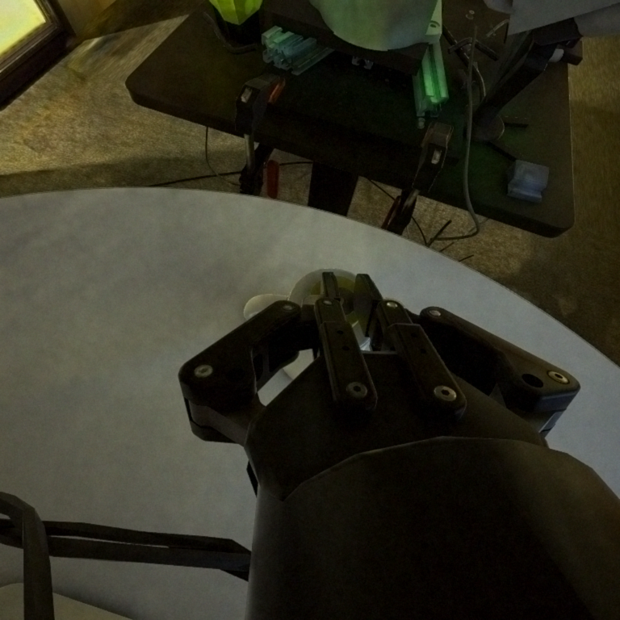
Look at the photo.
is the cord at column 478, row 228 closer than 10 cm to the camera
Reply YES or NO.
NO
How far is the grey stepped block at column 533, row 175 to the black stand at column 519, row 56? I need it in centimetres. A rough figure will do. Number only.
13
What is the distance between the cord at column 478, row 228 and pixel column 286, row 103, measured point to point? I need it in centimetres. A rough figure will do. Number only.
29
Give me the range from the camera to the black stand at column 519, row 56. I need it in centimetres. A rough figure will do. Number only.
32
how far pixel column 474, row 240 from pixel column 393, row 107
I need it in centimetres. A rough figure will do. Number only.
108
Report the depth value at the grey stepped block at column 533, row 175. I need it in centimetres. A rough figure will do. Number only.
35
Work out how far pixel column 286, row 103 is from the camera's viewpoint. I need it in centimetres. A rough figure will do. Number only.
37
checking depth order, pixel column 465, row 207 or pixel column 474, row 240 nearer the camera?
pixel column 465, row 207
